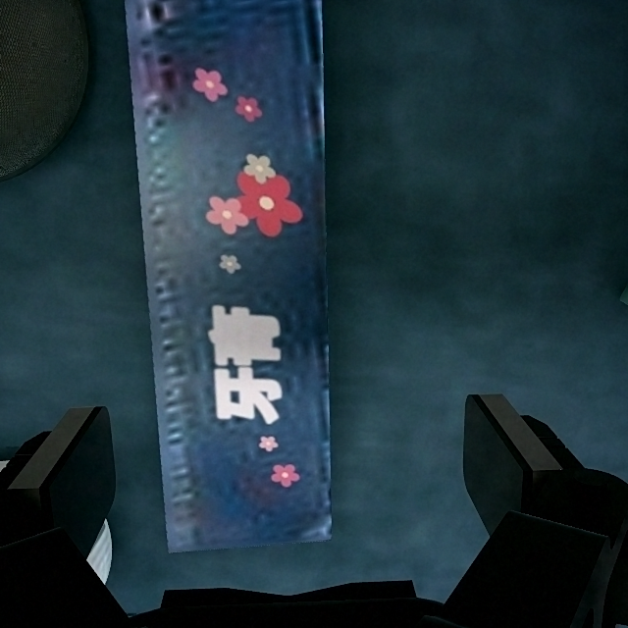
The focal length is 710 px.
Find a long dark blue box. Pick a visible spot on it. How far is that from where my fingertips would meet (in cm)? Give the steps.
Where the fingertips would meet: pixel (289, 437), depth ≈ 15.4 cm
Long dark blue box: pixel (260, 98), depth ≈ 18.1 cm
Forward = object depth − fingertip depth = 18.1 − 15.4 = 2.7 cm
Right of the fingertips ≈ -0.8 cm
Down from the fingertips ≈ -8.2 cm
Total distance = √(forward² + right² + down²) = √(2.7² + (-0.8)² + (-8.2)²) = 8.7 cm
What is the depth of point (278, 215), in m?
0.19
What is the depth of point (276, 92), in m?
0.18
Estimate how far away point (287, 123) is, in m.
0.18
